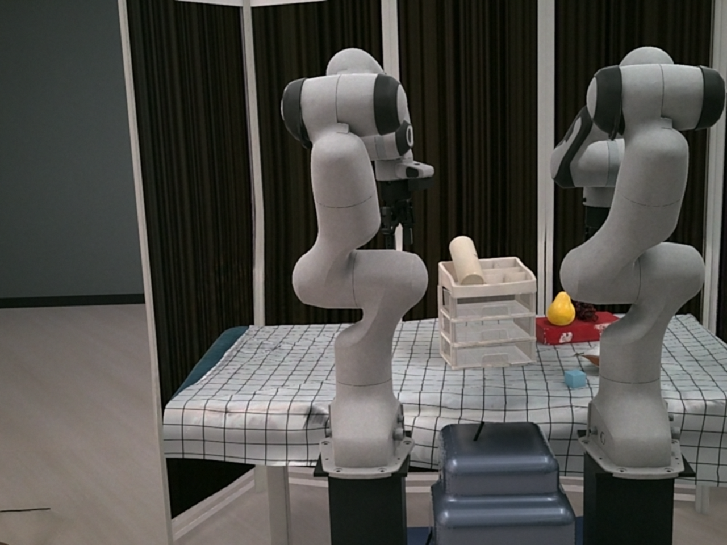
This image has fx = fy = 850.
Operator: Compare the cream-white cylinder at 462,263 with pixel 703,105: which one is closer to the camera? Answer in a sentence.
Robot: Pixel 703,105 is nearer.
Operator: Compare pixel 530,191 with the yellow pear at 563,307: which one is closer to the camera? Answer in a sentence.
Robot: The yellow pear at 563,307 is nearer.
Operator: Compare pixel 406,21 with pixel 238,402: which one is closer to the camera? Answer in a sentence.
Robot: Pixel 238,402 is nearer.
